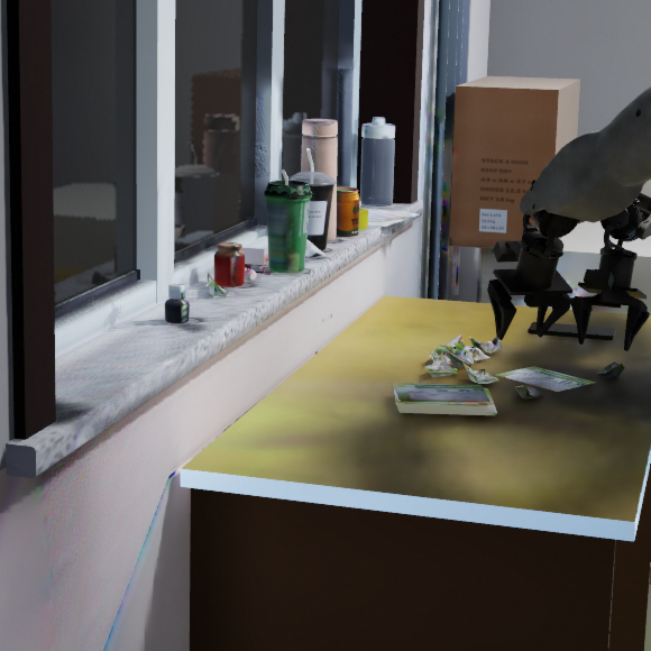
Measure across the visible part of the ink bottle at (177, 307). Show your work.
Actual size ≈ 5.6 cm
Opposite edges: (177, 282), (177, 322)
Size in the image = 322 − 282 = 40 px
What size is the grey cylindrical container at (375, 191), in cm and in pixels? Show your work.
Actual size ≈ 14.5 cm
Opposite edges: (376, 206), (378, 139)
Size in the image = √((378 − 376)² + (206 − 139)²) = 67 px
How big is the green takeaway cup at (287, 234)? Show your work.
Actual size ≈ 12.4 cm
Opposite edges: (287, 199), (287, 273)
Size in the image = 273 − 199 = 74 px
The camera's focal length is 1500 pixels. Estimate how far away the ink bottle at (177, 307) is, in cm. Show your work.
Distance from the camera = focal length × actual size / size in the image = 1500 × 5.6 / 40 = 210.0 cm
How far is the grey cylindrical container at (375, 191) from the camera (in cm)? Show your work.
Distance from the camera = focal length × actual size / size in the image = 1500 × 14.5 / 67 = 324.6 cm
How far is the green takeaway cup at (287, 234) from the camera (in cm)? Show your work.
Distance from the camera = focal length × actual size / size in the image = 1500 × 12.4 / 74 = 251.4 cm
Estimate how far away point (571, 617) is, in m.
1.93
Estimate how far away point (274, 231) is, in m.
2.48
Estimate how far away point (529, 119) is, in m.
3.42
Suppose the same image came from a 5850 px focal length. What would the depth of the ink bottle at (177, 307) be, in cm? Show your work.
Distance from the camera = focal length × actual size / size in the image = 5850 × 5.6 / 40 = 819.0 cm
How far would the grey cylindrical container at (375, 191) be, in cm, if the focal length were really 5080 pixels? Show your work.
Distance from the camera = focal length × actual size / size in the image = 5080 × 14.5 / 67 = 1099.4 cm
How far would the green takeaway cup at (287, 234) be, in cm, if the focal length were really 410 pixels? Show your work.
Distance from the camera = focal length × actual size / size in the image = 410 × 12.4 / 74 = 68.7 cm
